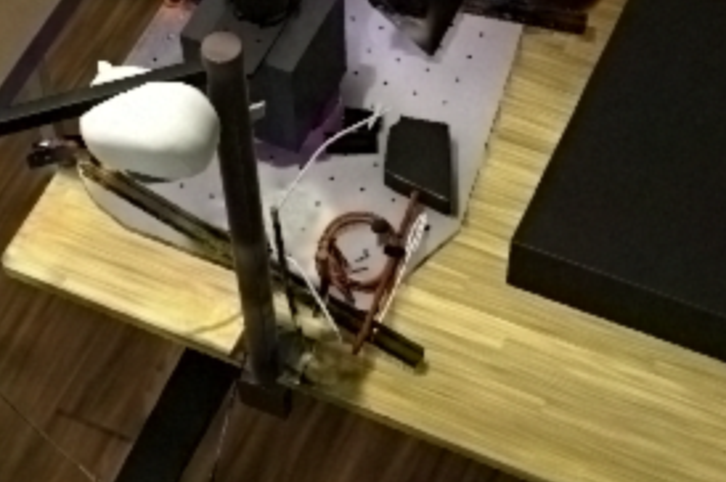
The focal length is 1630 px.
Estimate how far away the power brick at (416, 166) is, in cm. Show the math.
Physical size ~ 7.6 cm
Opposite edges: (384, 166), (449, 166)
Size in pixels = 449 - 384 = 65 px
Depth = focal length * physical size / size in pixels = 1630 * 7.6 / 65 = 190.6 cm
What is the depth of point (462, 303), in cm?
187.8
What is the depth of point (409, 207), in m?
1.895
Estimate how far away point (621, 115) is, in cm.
189.5
